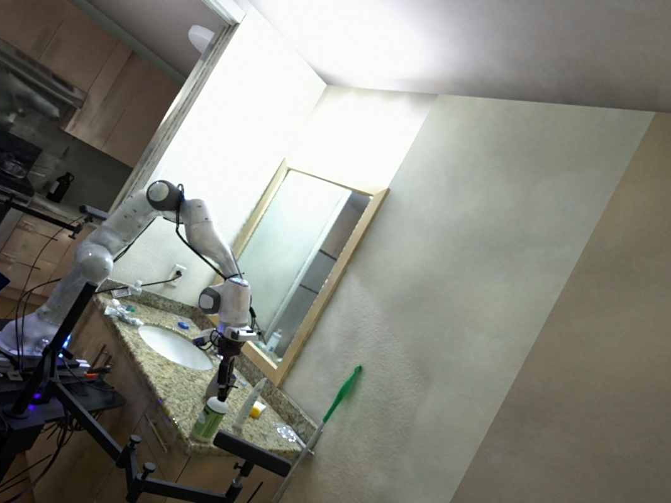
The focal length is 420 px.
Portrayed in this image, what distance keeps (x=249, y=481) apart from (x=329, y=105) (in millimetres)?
1935

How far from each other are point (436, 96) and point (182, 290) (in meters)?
1.689

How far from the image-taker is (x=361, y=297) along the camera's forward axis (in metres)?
1.789

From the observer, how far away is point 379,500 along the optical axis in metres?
1.422

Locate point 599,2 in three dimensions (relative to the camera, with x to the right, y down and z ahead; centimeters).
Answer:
(69.6, -65.7, 109.6)

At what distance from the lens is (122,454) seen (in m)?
0.897

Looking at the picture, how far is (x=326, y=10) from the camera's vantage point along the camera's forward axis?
1809mm

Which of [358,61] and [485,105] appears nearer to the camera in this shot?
[485,105]

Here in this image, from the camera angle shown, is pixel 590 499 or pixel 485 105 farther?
pixel 485 105

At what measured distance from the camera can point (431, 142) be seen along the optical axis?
1.878 m

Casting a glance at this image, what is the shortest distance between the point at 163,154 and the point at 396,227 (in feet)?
3.904

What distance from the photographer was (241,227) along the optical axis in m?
2.500

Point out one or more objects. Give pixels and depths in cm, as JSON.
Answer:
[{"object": "green soap pump bottle", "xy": [205, 421], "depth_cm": 128.5}]

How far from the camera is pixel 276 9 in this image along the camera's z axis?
202.7 centimetres

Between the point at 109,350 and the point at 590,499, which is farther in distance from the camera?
the point at 109,350

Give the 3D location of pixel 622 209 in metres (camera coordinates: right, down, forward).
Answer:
(0.896, -0.133, 1.299)

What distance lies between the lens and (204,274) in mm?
2442

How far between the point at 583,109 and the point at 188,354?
80.21 inches
